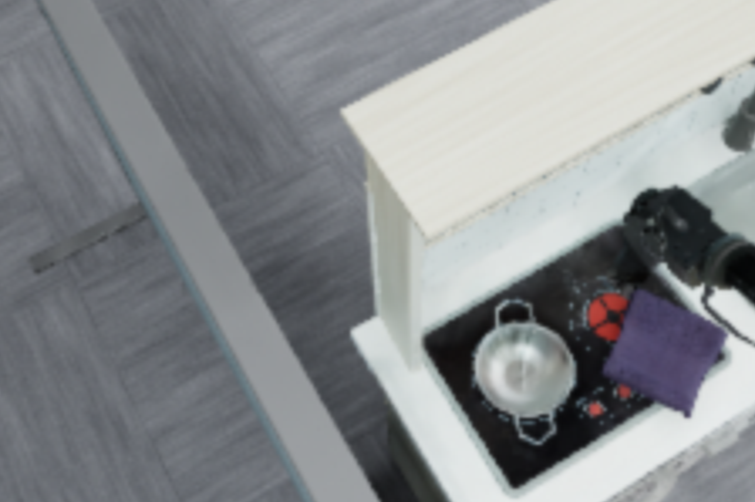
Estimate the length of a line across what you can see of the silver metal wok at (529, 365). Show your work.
Physical size ~ 9.4 cm
Opposite edges: (491, 400), (559, 338)
Size in pixels = sqrt((559 - 491)**2 + (400 - 338)**2) = 92 px
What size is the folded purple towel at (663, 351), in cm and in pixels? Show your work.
Physical size ~ 9.4 cm
Opposite edges: (620, 331), (707, 372)
Size in pixels = sqrt((707 - 620)**2 + (372 - 331)**2) = 96 px
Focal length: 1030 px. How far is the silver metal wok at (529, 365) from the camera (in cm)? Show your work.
Distance from the camera = focal length * physical size / size in pixels = 1030 * 9.4 / 92 = 105.2 cm
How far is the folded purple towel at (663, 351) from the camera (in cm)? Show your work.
Distance from the camera = focal length * physical size / size in pixels = 1030 * 9.4 / 96 = 100.9 cm
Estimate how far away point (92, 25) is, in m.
1.00
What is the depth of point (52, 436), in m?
1.70
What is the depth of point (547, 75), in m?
0.73
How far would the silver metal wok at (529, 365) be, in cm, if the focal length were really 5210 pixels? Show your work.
Distance from the camera = focal length * physical size / size in pixels = 5210 * 9.4 / 92 = 532.3 cm
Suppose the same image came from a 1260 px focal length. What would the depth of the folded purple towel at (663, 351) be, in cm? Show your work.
Distance from the camera = focal length * physical size / size in pixels = 1260 * 9.4 / 96 = 123.4 cm
